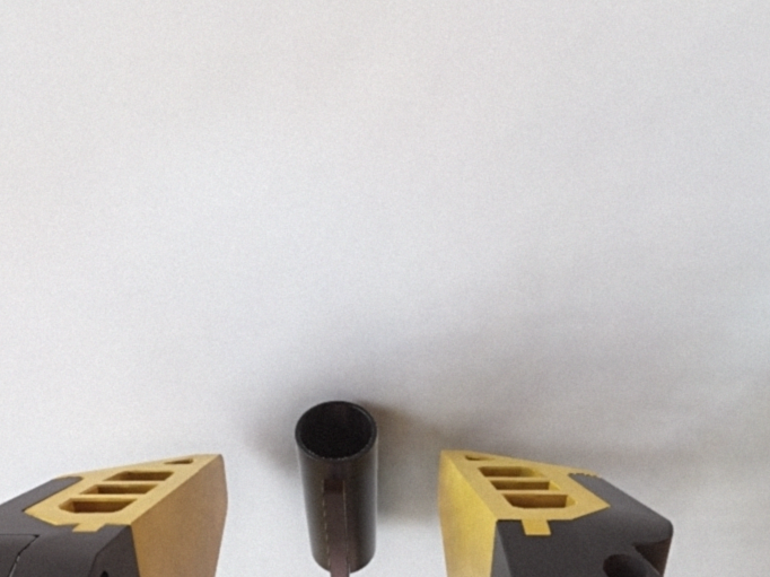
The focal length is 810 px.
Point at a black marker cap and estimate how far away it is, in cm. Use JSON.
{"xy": [337, 446], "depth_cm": 18.3}
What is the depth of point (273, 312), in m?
0.156
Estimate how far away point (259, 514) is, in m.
0.204
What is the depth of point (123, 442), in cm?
18.2
